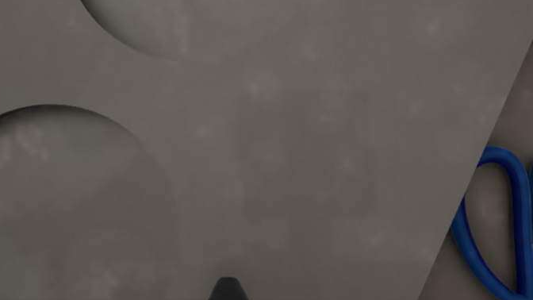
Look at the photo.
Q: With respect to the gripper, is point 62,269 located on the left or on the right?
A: I'm going with left.
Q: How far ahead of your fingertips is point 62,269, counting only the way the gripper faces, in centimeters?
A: Point 62,269: 3.3 cm.
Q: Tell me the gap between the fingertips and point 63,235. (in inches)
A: 2.6 in.
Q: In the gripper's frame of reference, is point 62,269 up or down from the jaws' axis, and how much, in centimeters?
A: Move 1.9 cm down.
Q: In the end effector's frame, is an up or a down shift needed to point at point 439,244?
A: It's down in the gripper's frame.
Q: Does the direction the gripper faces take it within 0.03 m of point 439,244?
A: no
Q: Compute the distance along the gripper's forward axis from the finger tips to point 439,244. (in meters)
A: Approx. 0.033 m.
